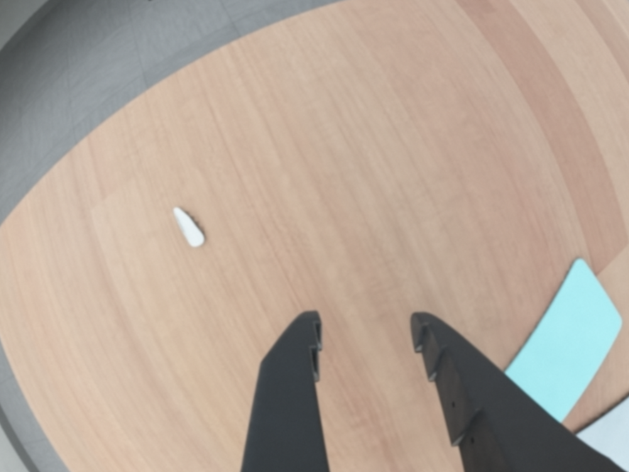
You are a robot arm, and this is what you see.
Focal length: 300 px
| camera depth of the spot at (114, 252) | 128 millimetres |
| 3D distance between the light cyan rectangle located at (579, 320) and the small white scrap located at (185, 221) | 206 millimetres |
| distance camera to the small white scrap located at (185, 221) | 124 millimetres |
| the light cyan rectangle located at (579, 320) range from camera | 115 millimetres |
